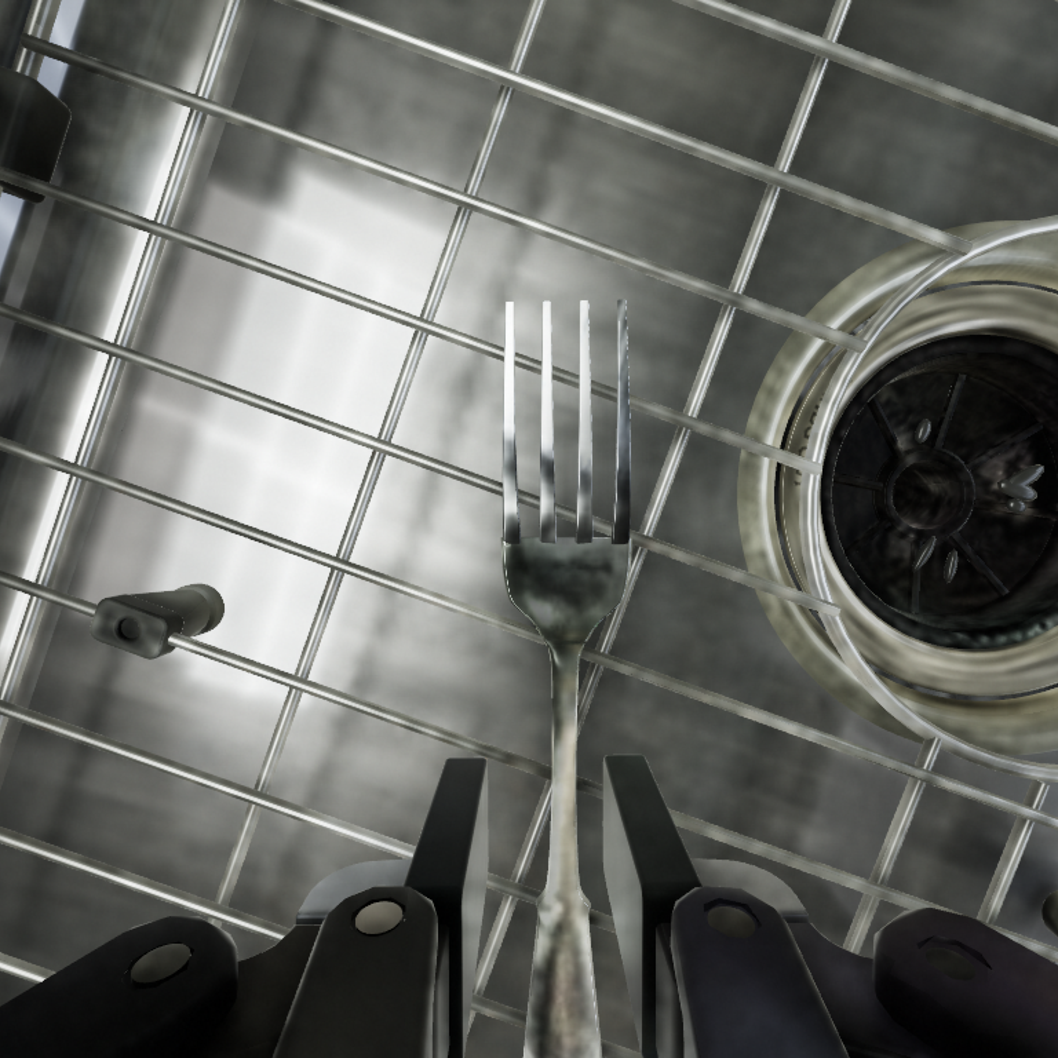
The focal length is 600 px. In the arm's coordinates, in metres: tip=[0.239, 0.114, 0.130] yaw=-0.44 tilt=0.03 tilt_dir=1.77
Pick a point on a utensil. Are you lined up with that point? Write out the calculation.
Utensil: pixel (561, 996)
Going straight down, the gripper lands at: (545, 708)
Gap right in the picture ≈ 0.003 m
Gap up in the picture ≈ -0.047 m
Picture right, in the arm's axes = (cos(yaw), sin(yaw)) = (cos(-0.44), sin(-0.44)) = (0.905, -0.426)
Picture up, in the arm's axes = (-sin(yaw), cos(yaw)) = (0.426, 0.905)
Move = gap right · picture right + gap up · picture up = 0.003 · (0.905, -0.426) + (-0.047) · (0.426, 0.905) = (-0.017, -0.044) m
Target = tip + move = (0.239, 0.114) + (-0.017, -0.044) = (0.222, 0.070) m
Length of the move = √((-0.017)² + (-0.044)²) = 0.047 m
Lined up (within 0.02 m)? 0.047 ≥ 0.02, so no
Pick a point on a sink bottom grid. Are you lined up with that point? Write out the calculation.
Sink bottom grid: pixel (2, 121)
Going straight down, the gripper lands at: (545, 708)
Gap right in the picture ≈ -0.113 m
Gap up in the picture ≈ 0.134 m
Picture right, in the arm's axes = (cos(yaw), sin(yaw)) = (cos(-0.44), sin(-0.44)) = (0.905, -0.426)
Picture up, in the arm's axes = (-sin(yaw), cos(yaw)) = (0.426, 0.905)
Move = gap right · picture right + gap up · picture up = -0.113 · (0.905, -0.426) + 0.134 · (0.426, 0.905) = (-0.045, 0.169) m
Target = tip + move = (0.239, 0.114) + (-0.045, 0.169) = (0.194, 0.283) m
Length of the move = √((-0.045)² + 0.169²) = 0.175 m
Lined up (within 0.02 m)? 0.175 ≥ 0.02, so no
